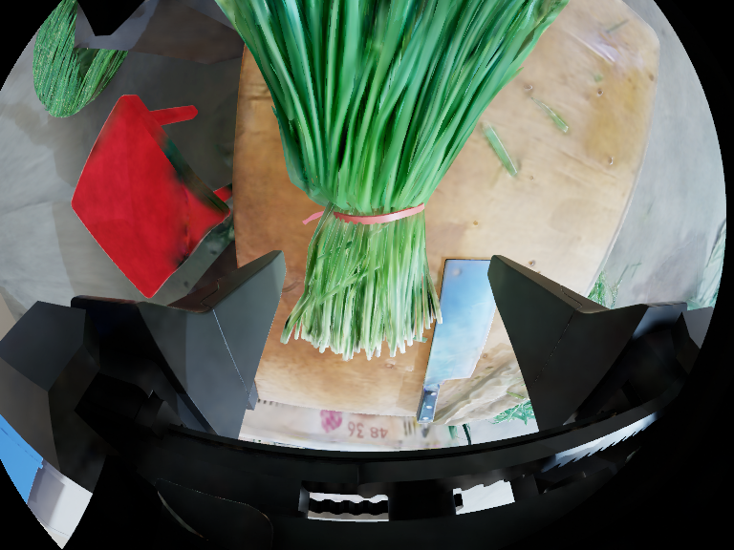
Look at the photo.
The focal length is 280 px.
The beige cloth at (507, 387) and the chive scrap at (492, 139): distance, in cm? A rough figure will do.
Approximately 33 cm.
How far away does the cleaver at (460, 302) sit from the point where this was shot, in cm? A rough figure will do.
Depth: 28 cm.
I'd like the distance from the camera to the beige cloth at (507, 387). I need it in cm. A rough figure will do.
Its depth is about 35 cm.
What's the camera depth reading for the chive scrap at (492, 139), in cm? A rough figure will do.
20 cm, roughly.
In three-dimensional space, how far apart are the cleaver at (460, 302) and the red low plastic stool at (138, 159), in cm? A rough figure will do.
Somewhere around 49 cm.
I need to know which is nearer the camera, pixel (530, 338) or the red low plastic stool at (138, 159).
Looks like pixel (530, 338).
